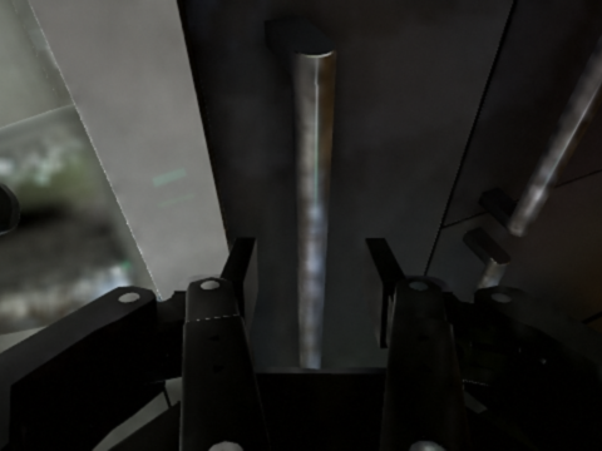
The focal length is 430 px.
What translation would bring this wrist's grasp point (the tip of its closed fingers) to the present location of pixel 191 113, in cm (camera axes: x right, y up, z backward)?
(-4.1, 5.2, 0.8)

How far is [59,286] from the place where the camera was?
26.5cm

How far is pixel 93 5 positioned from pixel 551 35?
0.224 meters

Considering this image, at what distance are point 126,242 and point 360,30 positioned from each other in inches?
7.30

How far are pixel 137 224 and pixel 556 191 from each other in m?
0.331

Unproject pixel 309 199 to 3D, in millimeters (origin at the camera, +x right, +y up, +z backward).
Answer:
(4, 11, -184)

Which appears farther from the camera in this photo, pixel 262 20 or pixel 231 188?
pixel 231 188

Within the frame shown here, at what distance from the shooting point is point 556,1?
21.2cm

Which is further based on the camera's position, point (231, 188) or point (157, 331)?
point (231, 188)

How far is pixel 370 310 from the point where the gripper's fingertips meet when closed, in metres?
0.029

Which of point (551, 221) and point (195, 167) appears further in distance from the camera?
point (551, 221)

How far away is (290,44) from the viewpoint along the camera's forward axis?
144 mm

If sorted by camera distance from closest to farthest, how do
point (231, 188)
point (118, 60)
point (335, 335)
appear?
point (118, 60) → point (231, 188) → point (335, 335)

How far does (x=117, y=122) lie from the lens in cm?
13.8

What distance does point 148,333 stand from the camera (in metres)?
0.099

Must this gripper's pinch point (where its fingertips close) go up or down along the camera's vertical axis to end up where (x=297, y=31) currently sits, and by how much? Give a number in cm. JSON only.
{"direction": "up", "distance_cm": 8.2}

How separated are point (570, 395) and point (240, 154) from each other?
0.505 feet

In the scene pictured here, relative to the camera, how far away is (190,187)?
168 millimetres

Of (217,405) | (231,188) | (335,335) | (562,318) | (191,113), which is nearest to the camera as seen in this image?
(217,405)

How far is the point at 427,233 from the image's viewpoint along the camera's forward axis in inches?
12.30

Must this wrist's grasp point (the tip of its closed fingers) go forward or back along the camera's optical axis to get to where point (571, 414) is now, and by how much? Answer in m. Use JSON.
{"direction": "back", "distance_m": 0.070}

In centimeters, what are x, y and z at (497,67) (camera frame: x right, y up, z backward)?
(10.4, 8.4, -22.6)

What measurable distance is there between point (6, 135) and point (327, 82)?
230 mm

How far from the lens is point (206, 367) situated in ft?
0.229

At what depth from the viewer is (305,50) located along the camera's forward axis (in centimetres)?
14.0

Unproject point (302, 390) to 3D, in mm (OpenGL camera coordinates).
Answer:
(0, -29, -74)

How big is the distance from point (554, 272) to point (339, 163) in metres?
0.387
